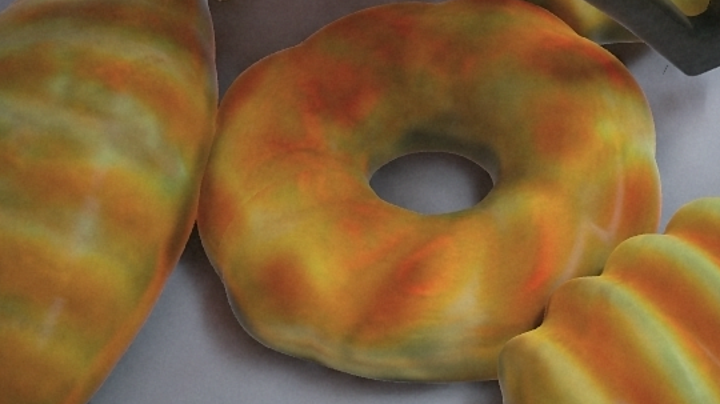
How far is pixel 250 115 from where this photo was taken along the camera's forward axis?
52.0 centimetres

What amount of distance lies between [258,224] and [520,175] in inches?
2.33

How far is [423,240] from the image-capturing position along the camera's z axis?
1.615 ft

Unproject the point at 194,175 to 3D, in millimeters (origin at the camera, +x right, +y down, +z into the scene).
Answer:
(-37, -6, 511)

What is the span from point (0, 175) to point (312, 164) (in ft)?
0.224

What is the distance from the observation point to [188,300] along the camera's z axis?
0.513m

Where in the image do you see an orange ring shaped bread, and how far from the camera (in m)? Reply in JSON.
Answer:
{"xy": [583, 158], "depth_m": 0.502}

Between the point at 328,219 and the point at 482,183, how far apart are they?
4.8 cm

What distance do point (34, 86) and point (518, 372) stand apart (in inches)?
4.94

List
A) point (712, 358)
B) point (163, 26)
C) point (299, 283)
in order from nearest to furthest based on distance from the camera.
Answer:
point (712, 358), point (299, 283), point (163, 26)

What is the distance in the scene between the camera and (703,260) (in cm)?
45.4

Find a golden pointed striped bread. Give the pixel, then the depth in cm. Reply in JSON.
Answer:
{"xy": [64, 240], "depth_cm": 48.7}

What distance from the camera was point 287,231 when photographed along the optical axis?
0.495 metres

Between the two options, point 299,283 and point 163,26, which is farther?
point 163,26

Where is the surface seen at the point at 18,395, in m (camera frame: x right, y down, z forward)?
(-0.071, 0.040, 0.479)

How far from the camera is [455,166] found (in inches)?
20.95

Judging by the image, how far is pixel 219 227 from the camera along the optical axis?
506 millimetres

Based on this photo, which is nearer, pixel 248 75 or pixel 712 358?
pixel 712 358

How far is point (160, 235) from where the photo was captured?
500mm
